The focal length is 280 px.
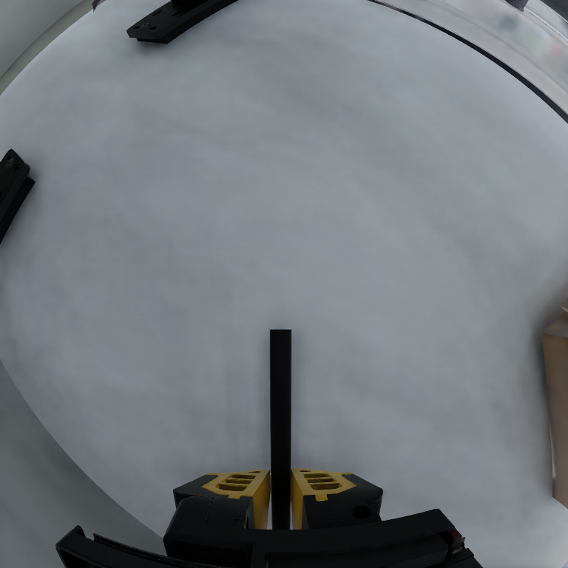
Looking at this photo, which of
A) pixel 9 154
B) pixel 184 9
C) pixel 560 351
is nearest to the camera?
pixel 560 351

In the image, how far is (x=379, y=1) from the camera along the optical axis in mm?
223

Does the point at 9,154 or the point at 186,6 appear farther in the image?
the point at 186,6

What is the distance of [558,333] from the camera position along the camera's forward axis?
12.4 centimetres

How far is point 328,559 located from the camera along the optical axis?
1.52 inches

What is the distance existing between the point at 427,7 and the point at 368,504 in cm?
46.6

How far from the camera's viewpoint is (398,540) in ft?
0.13

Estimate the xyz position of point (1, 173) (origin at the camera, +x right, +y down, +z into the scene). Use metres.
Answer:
(-0.297, -0.116, 0.170)

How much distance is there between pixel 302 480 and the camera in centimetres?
9.1

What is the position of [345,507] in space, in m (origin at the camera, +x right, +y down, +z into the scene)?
(0.018, 0.064, 0.061)

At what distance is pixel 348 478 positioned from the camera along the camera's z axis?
3.51 inches

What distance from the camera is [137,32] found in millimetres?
198

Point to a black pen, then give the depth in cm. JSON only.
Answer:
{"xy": [283, 502], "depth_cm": 11.1}

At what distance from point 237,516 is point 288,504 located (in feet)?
0.27

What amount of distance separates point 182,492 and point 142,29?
401 millimetres

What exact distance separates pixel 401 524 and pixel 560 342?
176 millimetres

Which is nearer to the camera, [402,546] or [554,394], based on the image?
[402,546]

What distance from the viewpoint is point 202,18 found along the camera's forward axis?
22.4 centimetres
